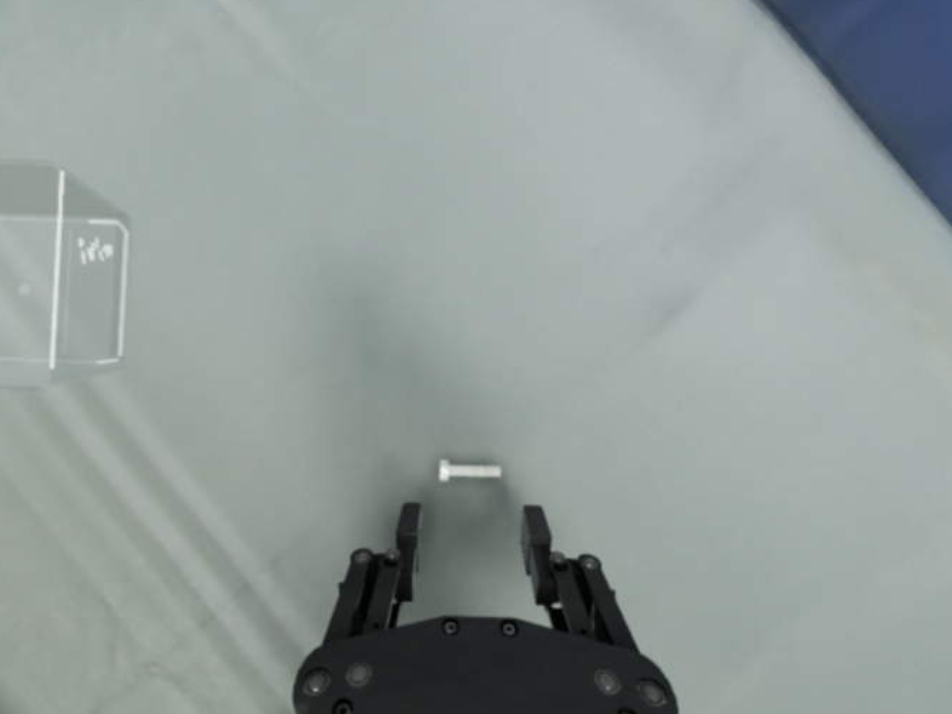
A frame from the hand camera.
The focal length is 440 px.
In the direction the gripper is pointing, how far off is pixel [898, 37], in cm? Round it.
Pixel [898, 37]: 11 cm.
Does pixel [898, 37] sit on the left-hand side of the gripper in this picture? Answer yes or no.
No
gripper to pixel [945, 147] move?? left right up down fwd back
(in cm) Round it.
It needs 23 cm to the right, 14 cm up and 11 cm forward.
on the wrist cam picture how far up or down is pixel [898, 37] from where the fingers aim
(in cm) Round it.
19 cm up relative to the gripper axis.
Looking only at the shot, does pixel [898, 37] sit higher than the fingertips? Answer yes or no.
Yes.
